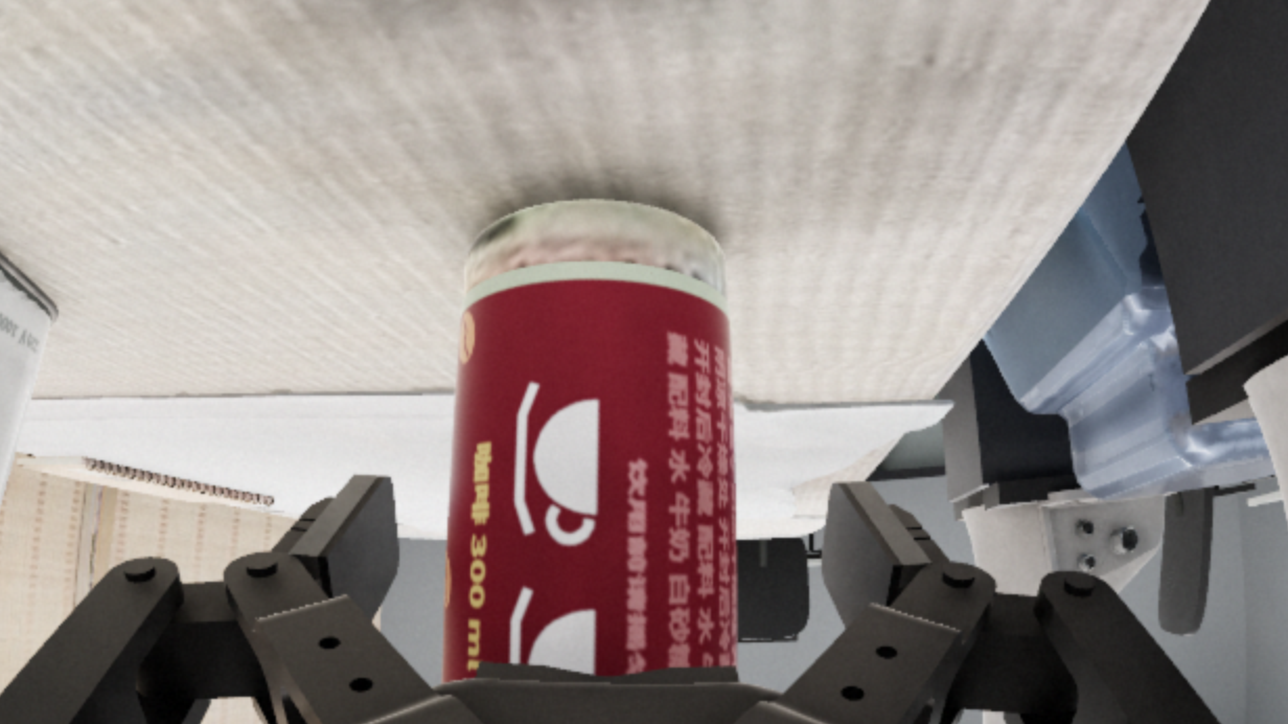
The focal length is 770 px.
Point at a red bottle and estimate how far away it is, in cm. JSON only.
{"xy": [563, 379], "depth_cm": 12.4}
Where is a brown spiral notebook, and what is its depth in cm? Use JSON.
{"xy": [147, 478], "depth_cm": 55.5}
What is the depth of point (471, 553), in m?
0.12
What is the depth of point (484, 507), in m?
0.12
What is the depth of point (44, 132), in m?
0.11
